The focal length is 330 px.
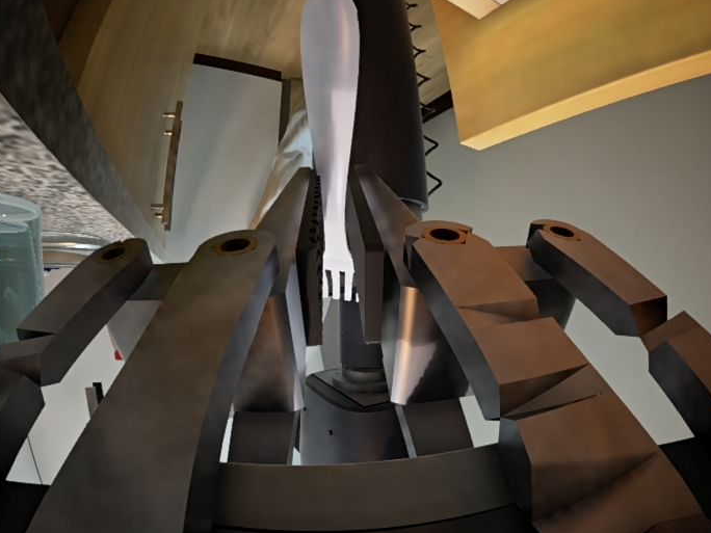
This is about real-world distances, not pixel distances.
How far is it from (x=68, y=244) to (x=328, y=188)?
0.250m

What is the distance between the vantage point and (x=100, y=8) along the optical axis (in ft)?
0.289

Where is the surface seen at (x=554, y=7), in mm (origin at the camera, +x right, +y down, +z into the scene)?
(99, -125, 108)

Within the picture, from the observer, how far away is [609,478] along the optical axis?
0.042 ft

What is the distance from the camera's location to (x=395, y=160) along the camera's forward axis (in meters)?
0.424

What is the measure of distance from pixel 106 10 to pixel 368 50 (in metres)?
0.417

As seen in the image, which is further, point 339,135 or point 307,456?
point 307,456

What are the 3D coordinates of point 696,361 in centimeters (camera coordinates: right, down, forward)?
(3.1, 0.9, 1.8)

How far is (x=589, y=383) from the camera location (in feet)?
0.063

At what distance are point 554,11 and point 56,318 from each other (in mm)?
202

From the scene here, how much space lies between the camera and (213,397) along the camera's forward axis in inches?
0.78

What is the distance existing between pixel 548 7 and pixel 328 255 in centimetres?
16.5

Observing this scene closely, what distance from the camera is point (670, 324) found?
0.079 ft

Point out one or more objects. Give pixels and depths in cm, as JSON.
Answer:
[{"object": "white plastic fork", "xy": [321, 29], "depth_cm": 6.2}]

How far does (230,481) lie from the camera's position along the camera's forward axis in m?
0.018

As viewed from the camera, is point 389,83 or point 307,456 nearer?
point 389,83

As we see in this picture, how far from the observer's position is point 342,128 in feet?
0.272
